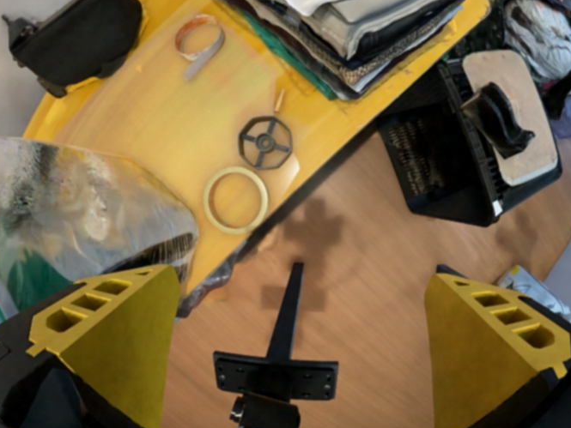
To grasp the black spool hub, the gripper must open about 2.9 inches.
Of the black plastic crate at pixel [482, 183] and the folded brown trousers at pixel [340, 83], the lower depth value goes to the folded brown trousers.
